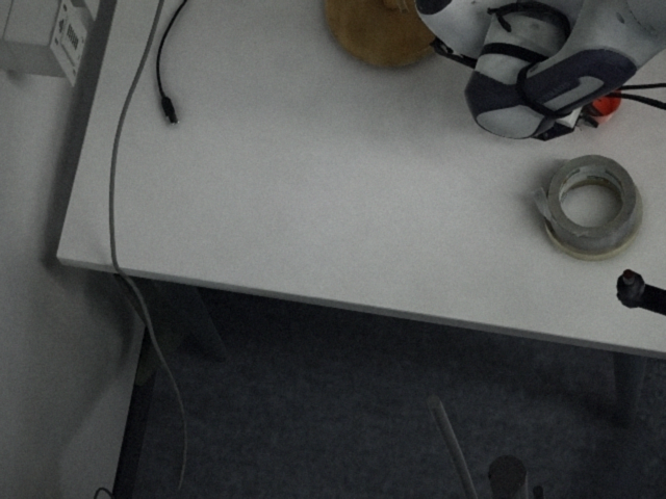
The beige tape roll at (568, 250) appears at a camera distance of 262 centimeters.
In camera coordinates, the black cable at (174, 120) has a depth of 274 centimeters.
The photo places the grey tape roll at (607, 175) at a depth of 261 centimeters.
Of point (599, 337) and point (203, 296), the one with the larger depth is point (203, 296).
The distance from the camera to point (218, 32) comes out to 278 centimeters.
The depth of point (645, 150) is 267 centimeters.
